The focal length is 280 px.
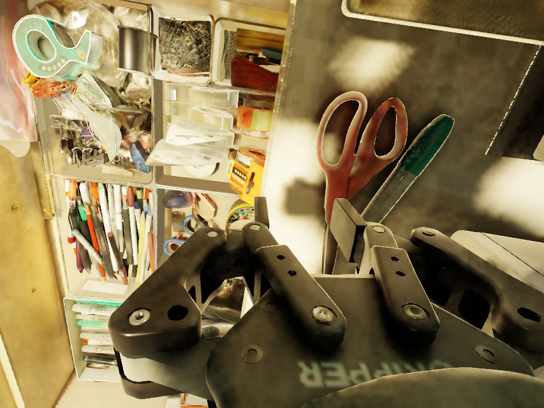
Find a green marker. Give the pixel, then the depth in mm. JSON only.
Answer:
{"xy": [396, 181], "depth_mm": 252}

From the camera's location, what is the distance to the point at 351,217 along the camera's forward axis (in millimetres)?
145

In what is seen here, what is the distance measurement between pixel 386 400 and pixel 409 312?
43mm

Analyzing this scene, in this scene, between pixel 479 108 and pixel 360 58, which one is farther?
pixel 479 108

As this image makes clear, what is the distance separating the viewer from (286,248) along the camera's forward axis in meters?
0.101

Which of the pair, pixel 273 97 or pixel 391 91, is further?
pixel 273 97

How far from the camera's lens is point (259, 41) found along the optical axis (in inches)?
13.05

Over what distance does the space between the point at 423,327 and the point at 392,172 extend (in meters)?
0.207

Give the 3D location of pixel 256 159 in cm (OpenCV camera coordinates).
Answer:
(-2.2, -6.2, 38.3)

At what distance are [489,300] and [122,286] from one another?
0.561m

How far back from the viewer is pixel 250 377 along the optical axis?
0.207 feet

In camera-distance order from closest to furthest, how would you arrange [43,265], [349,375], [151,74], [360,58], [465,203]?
[349,375], [360,58], [465,203], [151,74], [43,265]

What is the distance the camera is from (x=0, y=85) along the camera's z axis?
0.317 m

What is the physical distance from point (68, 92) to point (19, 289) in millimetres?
322

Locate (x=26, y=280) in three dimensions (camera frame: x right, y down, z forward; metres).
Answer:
(-0.405, 0.126, 0.441)

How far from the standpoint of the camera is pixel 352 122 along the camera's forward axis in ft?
0.751

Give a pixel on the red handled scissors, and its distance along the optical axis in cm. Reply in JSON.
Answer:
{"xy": [365, 167], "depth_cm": 24.6}

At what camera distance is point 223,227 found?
0.502m

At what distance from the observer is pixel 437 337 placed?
0.258 feet

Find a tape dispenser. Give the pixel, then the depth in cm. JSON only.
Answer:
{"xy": [85, 52], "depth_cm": 30.9}
